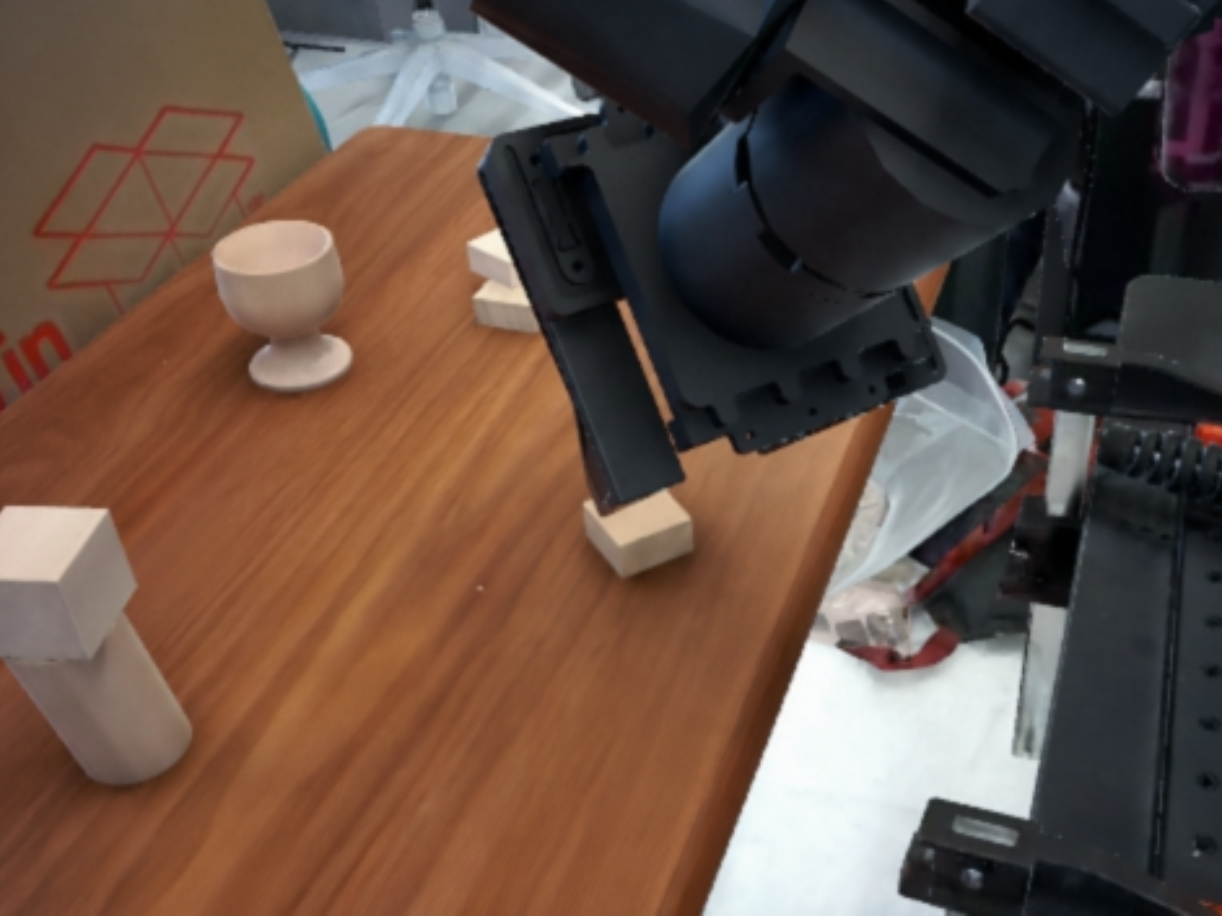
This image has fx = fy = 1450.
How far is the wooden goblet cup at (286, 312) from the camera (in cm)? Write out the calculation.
Real size ≈ 7.1 cm
Edge pixels: (268, 223), (302, 391)
Size in the image = √((302 - 268)² + (391 - 223)²) = 171 px
Depth = focal length × real size / size in the image = 1450 × 7.1 / 171 = 60.2 cm
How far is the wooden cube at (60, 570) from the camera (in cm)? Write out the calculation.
Real size ≈ 4.0 cm
Edge pixels: (60, 509), (60, 659)
Size in the image = 659 - 509 = 150 px
Depth = focal length × real size / size in the image = 1450 × 4.0 / 150 = 38.7 cm
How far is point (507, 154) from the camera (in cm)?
38.0
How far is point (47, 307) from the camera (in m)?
0.63
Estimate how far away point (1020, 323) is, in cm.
208.9
